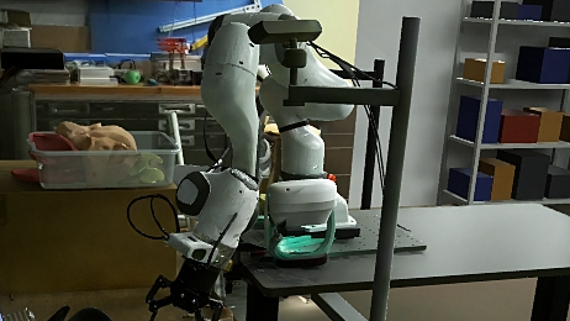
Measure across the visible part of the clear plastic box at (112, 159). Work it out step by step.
Actual span ≈ 32.6 cm
Edges: (35, 161), (174, 158)
Span in the image = √((174 - 35)² + (161 - 158)²) = 139 px
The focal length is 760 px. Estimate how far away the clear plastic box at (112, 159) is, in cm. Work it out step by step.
Depth = focal length × actual span / span in the image = 760 × 32.6 / 139 = 178.2 cm
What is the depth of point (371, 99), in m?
1.375
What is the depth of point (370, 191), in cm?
247.6
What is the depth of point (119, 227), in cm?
187.7
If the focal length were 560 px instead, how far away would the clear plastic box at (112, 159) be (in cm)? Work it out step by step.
Depth = focal length × actual span / span in the image = 560 × 32.6 / 139 = 131.3 cm
